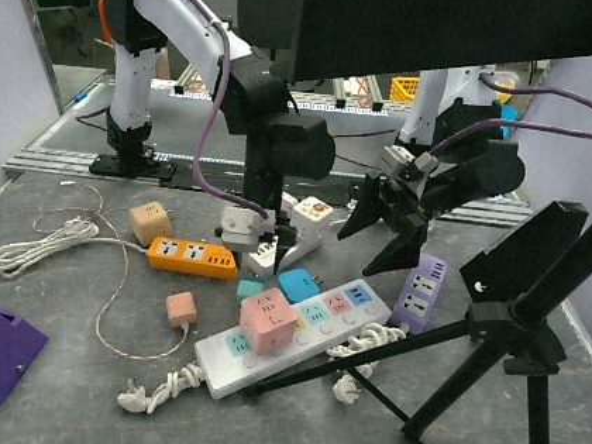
[request] is the pink cube socket adapter at <264, 310> nearer to camera compared to the bundled white power cord at <85, 233>
Return JSON.
[reply] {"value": true}
[request] How far apart, point to point, are pixel <285, 329> and the bundled white power cord at <85, 233>? (in m) Return JSON.
[reply] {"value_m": 0.424}
[request] Say the depth of the tan cube socket adapter at <157, 219>. (in m) Return JSON.
[reply] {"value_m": 0.625}
[request] Guess how far the long white power strip at <340, 315> is from the lens. (in m) Return JSON.
[reply] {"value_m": 0.557}
[request] Distance between the long white power strip at <340, 315> and the pink cube socket adapter at <264, 310> please
(in m) Return JSON.
[reply] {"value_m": 0.139}
[request] Tell me: pixel <285, 329> or the orange power strip at <165, 255>, which is nearer the camera? Return JSON.
[reply] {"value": "pixel <285, 329>"}
[request] What's the depth to pixel <133, 137>? (in m) Return JSON.
[reply] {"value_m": 0.717}
[request] Less than 2 metres between the lens and pixel <343, 250>? Return JSON.
[reply] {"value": true}
